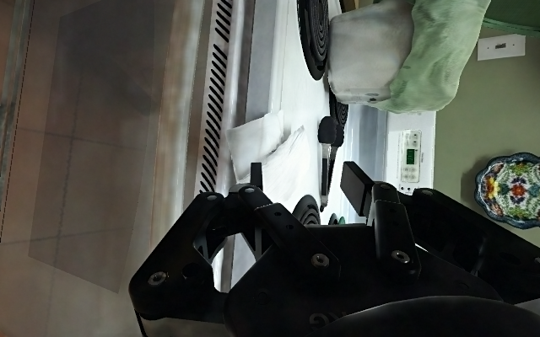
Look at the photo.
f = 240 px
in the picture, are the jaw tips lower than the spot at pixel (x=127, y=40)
yes

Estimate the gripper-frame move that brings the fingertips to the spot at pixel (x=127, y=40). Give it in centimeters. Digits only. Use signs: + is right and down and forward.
[-22.4, -9.8, 27.3]

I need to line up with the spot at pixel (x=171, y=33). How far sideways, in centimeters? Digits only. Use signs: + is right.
-11.6

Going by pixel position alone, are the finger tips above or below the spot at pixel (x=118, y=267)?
above

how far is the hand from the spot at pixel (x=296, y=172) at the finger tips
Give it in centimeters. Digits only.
9.7

